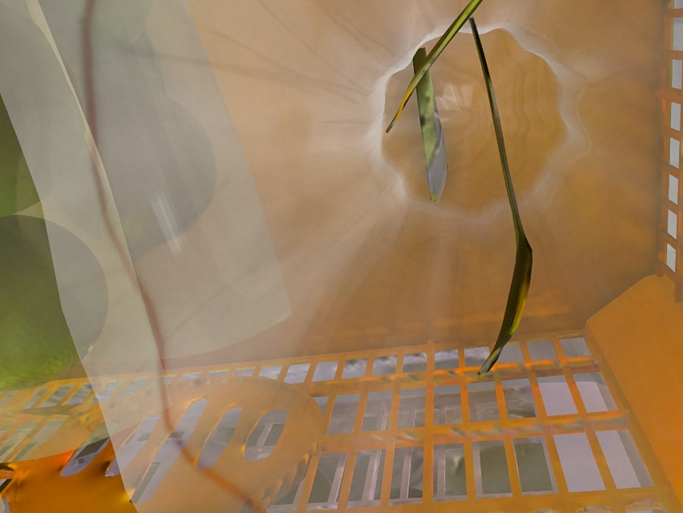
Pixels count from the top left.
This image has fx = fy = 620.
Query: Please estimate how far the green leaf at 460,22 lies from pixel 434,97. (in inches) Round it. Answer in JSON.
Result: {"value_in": 3}
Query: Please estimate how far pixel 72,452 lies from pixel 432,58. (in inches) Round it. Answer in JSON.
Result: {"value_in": 8}
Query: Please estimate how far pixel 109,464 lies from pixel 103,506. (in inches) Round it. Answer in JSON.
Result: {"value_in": 1}
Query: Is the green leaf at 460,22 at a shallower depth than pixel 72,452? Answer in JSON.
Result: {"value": true}
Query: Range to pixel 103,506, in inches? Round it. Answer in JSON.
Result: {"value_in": 9}
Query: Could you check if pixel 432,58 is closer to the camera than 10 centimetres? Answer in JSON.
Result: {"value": false}
